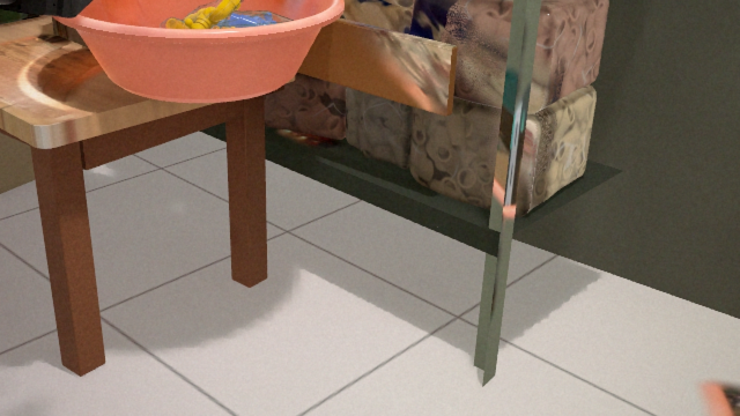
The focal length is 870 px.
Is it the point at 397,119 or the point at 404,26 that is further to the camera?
the point at 397,119

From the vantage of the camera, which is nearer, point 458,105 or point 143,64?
point 143,64

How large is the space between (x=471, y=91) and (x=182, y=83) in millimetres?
378

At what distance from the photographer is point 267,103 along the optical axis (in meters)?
1.45

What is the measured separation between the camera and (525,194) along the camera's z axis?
117.1 cm

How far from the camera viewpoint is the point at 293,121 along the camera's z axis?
1.45 metres

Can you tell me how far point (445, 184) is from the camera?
1.24 metres

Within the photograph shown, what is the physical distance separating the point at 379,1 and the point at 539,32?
0.875ft

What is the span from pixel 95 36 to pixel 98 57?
5.0 centimetres

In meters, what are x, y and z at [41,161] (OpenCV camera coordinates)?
(-0.406, -0.058, 1.070)

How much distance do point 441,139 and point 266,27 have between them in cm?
33.0

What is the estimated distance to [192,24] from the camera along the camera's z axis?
3.912 feet

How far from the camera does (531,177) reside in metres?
1.16

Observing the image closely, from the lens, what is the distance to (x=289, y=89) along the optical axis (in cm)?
142.4

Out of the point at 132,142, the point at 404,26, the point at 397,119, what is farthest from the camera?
the point at 397,119

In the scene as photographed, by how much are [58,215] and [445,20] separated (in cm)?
56.0

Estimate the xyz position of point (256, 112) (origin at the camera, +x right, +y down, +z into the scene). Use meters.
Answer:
(-0.172, -0.144, 1.310)

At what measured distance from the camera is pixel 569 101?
120.9 cm

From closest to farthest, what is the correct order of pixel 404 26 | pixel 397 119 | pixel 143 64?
pixel 143 64, pixel 404 26, pixel 397 119

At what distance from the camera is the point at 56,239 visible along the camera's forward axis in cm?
111.2

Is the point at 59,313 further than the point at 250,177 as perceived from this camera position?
No

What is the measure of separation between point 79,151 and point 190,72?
186mm

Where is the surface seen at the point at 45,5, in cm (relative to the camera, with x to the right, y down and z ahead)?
(-28.2, -17.6, 75.3)
